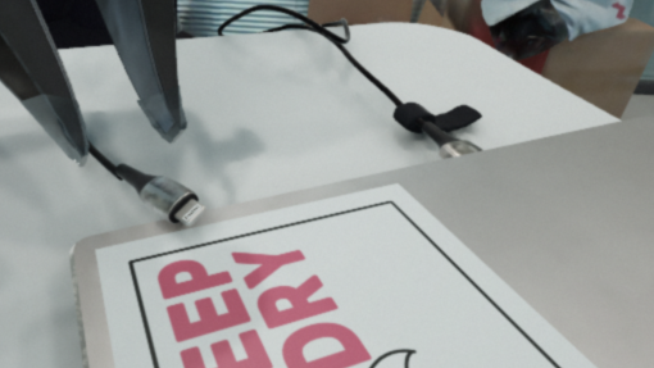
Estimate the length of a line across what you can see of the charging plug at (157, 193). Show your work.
Physical span: about 1.0 cm
Edge pixels: (148, 208), (168, 178)
Apparent span = sqrt((168 - 148)^2 + (208 - 178)^2) = 36 px
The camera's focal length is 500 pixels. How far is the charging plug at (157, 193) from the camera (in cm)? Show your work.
Distance from the camera = focal length * physical span / apparent span = 500 * 1.0 / 36 = 13.9 cm
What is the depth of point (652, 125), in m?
0.194
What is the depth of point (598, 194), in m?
0.153
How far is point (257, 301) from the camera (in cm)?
11.3
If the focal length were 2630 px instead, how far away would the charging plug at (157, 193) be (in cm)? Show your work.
Distance from the camera = focal length * physical span / apparent span = 2630 * 1.0 / 36 = 73.1 cm
